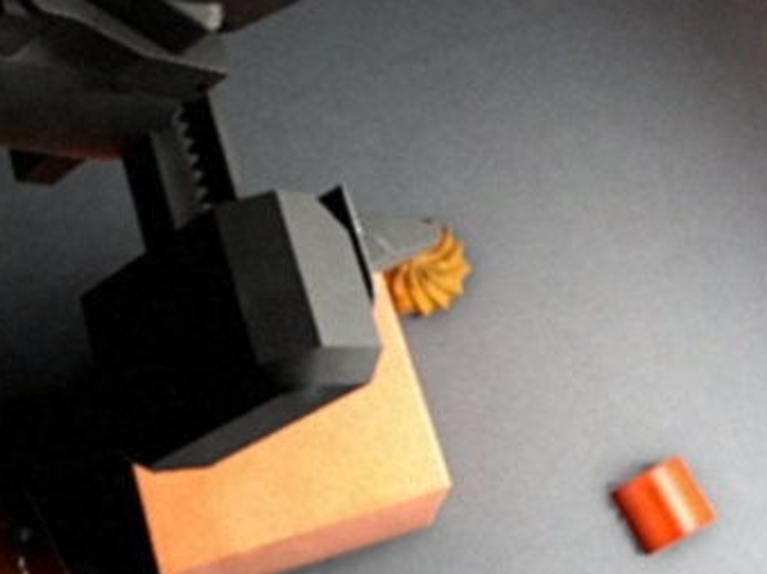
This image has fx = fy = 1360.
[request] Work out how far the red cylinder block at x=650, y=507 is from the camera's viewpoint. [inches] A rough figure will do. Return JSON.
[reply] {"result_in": 21}
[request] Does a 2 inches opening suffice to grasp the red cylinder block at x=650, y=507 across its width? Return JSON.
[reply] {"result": true}
